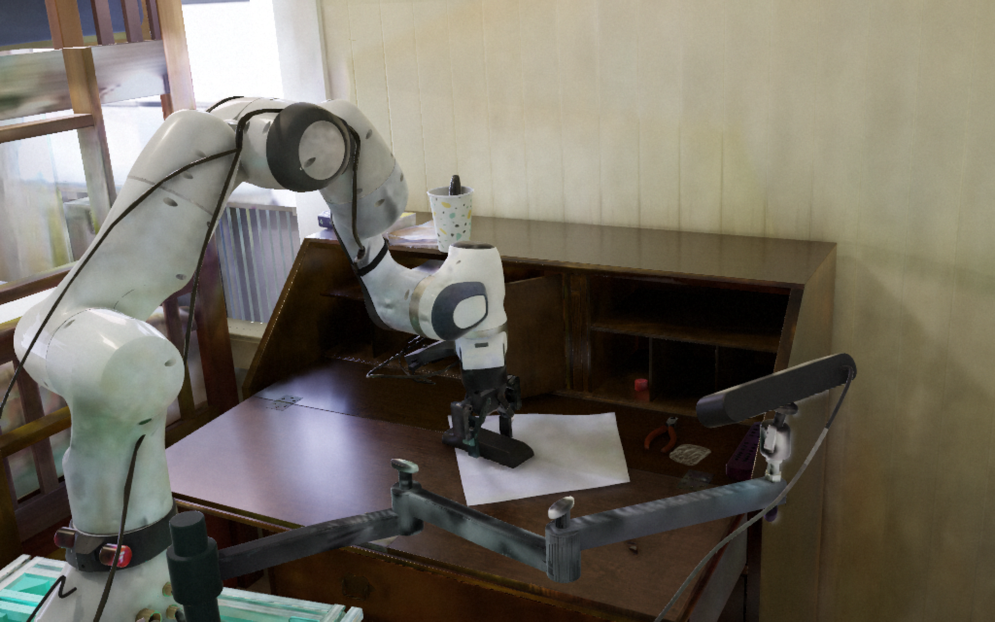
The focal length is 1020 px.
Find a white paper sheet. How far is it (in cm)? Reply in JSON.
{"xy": [557, 462], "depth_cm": 163.7}
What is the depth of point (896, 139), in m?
1.768
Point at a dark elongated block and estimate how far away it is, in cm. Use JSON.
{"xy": [513, 453], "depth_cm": 162.8}
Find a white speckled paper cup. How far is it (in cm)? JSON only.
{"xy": [447, 217], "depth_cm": 188.0}
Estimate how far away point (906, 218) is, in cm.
180.0
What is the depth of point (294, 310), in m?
2.055
